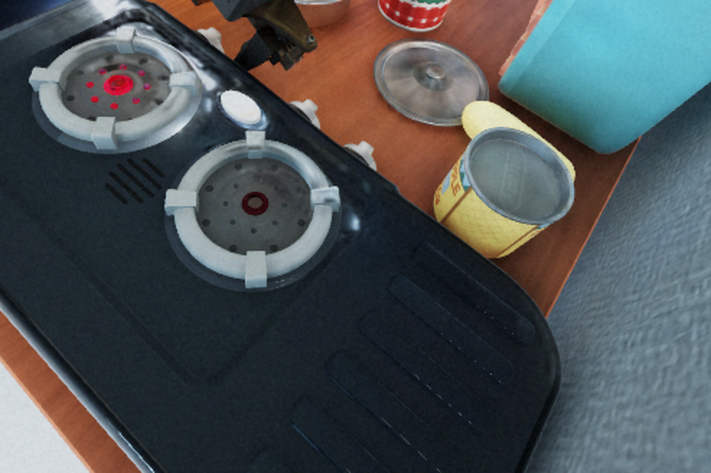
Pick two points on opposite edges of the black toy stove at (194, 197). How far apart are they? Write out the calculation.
Actual size ~ 17.2 cm
Edge pixels: (43, 360), (285, 102)
Apparent size = sqrt((285 - 43)**2 + (360 - 102)**2) = 354 px
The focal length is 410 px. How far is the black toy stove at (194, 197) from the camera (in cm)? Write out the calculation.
Distance = focal length * actual size / apparent size = 410 * 17.2 / 354 = 19.9 cm
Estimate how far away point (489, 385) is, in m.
0.185
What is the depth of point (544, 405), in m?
0.184
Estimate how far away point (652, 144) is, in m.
0.334
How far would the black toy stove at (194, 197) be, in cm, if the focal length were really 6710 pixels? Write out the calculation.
Distance = focal length * actual size / apparent size = 6710 * 17.2 / 354 = 326.0 cm
